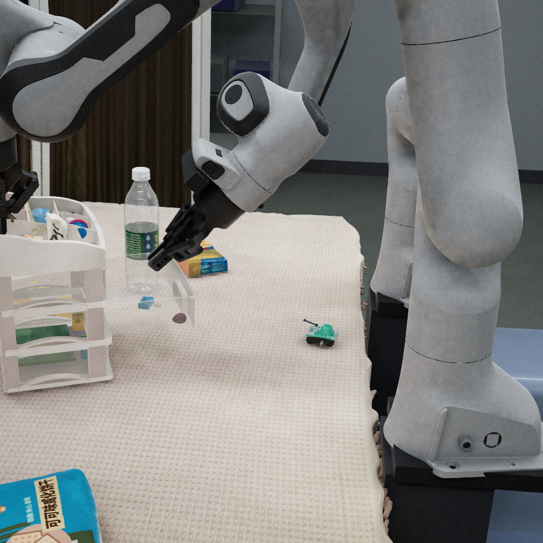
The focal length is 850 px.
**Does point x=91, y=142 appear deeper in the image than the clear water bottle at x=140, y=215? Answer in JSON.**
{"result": true}

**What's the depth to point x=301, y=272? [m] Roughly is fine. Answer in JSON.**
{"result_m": 1.7}

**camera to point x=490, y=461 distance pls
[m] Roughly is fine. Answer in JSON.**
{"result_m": 1.1}

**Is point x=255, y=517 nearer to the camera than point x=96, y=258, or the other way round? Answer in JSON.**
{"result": "point x=255, y=517"}

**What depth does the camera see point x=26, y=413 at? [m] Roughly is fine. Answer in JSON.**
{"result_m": 1.2}

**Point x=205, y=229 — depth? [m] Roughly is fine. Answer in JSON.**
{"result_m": 1.3}

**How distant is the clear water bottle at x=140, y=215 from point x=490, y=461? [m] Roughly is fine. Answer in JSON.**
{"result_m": 0.8}

